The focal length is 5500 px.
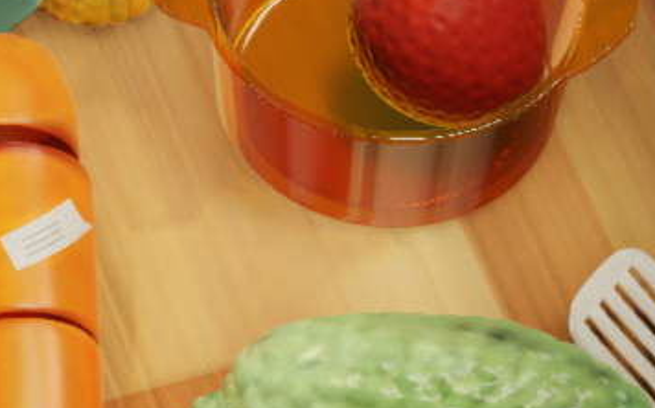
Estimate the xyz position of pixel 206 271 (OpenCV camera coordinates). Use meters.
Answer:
(-0.025, 0.014, 1.163)

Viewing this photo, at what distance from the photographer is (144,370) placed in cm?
114.7

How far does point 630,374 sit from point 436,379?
0.070 m

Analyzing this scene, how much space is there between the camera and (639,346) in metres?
1.157

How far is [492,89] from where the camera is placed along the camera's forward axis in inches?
45.72

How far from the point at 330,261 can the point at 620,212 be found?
0.210ft

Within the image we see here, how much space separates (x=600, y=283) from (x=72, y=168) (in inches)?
4.40

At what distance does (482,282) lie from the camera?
116.5cm

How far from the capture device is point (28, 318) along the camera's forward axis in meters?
1.113

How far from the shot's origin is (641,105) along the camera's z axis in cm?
119.5

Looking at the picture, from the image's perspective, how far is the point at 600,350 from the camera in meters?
1.132

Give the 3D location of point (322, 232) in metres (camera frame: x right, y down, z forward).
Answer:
(-0.001, 0.006, 1.170)

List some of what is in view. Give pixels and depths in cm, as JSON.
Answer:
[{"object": "red fruit", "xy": [438, 4], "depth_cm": 115.4}, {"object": "orange carrot", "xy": [15, 195], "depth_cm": 112.7}]

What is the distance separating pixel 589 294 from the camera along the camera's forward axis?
3.725ft
